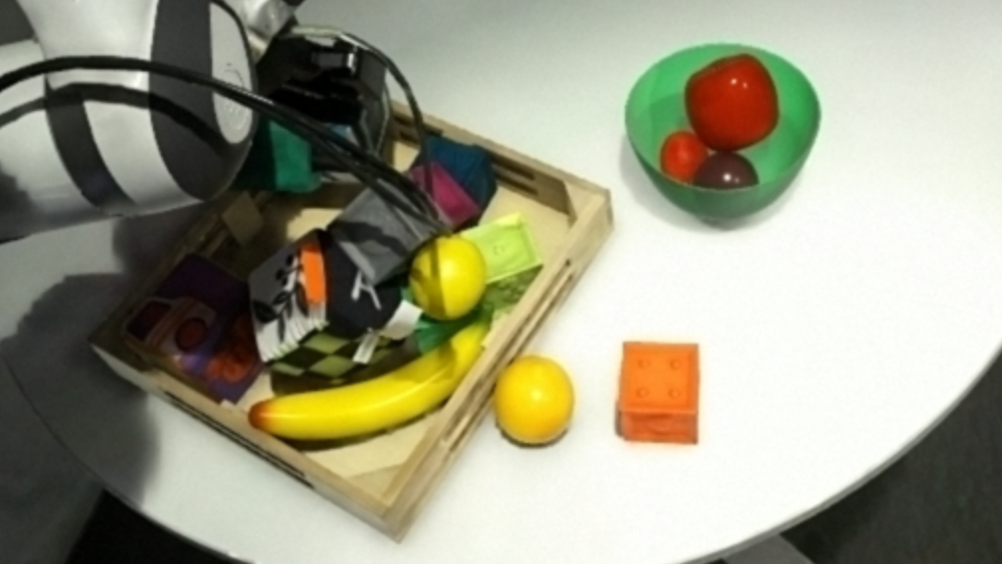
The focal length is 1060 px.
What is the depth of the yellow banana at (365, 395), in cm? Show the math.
True size ≈ 15.2 cm
Endpoints: (278, 435), (479, 345)
Size in the image = sqrt((479 - 278)^2 + (435 - 345)^2) = 220 px
Distance from the camera = focal length * true size / size in the image = 1060 * 15.2 / 220 = 73.2 cm
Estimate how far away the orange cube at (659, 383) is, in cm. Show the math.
True size ≈ 7.4 cm
Endpoints: (657, 442), (661, 341)
Size in the image = sqrt((661 - 657)^2 + (442 - 341)^2) = 101 px
Distance from the camera = focal length * true size / size in the image = 1060 * 7.4 / 101 = 77.7 cm
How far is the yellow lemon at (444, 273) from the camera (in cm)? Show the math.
True size ≈ 5.4 cm
Endpoints: (421, 250), (476, 304)
Size in the image = sqrt((476 - 421)^2 + (304 - 250)^2) = 77 px
Distance from the camera = focal length * true size / size in the image = 1060 * 5.4 / 77 = 74.3 cm
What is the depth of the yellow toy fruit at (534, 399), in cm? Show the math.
True size ≈ 6.0 cm
Endpoints: (534, 355), (534, 442)
Size in the image = 442 - 355 = 87 px
Distance from the camera = focal length * true size / size in the image = 1060 * 6.0 / 87 = 73.1 cm
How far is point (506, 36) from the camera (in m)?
1.02
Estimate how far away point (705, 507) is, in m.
0.73
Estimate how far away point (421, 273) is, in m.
0.74
